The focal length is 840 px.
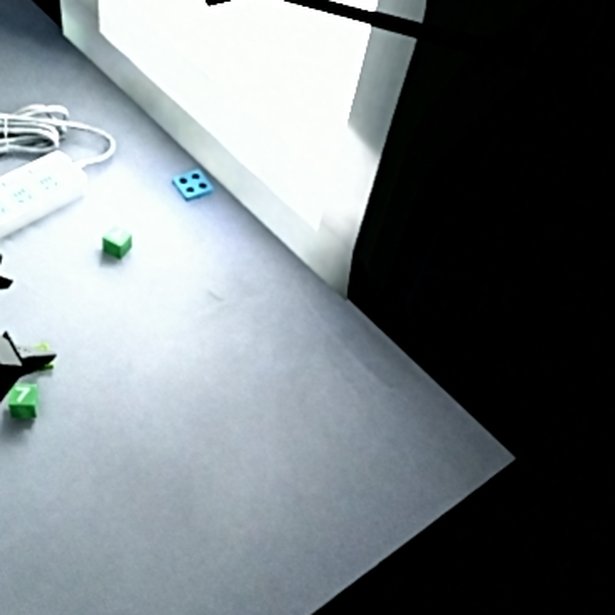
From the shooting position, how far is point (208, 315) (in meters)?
1.10

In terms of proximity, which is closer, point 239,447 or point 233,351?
point 239,447

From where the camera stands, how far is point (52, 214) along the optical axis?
3.819ft

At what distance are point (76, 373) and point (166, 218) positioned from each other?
288mm

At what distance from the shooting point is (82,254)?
112.8cm

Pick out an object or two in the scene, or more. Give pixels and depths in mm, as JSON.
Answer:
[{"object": "white power strip", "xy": [47, 179], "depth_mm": 1160}, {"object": "coiled power strip cable", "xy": [24, 129], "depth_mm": 1202}]

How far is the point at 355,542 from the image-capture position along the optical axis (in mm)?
936

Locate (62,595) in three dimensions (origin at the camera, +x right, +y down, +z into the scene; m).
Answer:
(-0.253, 0.298, 0.843)

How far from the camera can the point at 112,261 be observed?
1130 mm

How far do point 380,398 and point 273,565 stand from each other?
0.27 m

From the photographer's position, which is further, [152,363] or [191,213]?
[191,213]

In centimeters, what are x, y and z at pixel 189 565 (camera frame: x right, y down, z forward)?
(-12.7, 27.8, 88.6)

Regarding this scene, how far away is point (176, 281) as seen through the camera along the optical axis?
3.696 feet

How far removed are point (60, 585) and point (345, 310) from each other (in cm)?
51.2

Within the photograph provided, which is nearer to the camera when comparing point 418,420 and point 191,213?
point 418,420

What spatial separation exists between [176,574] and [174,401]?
21.6 centimetres

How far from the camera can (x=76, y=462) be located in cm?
93.9

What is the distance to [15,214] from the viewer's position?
43.84 inches
